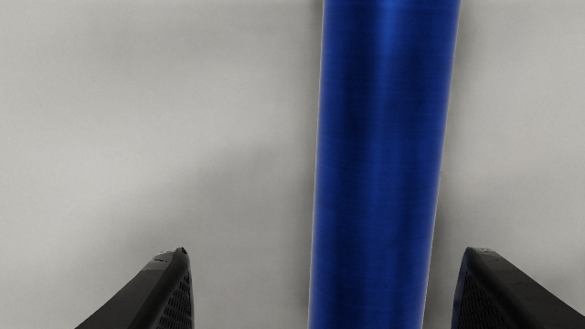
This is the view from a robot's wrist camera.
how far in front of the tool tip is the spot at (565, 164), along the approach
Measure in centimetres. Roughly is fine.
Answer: 4
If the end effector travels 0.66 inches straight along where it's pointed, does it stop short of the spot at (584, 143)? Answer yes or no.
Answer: yes
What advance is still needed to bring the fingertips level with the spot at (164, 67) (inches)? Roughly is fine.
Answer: 2
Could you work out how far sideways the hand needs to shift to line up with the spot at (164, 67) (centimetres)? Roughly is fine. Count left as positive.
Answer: 4
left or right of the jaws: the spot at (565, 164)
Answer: right
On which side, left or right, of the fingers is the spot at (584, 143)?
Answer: right
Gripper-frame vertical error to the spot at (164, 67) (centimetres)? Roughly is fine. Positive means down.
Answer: -3
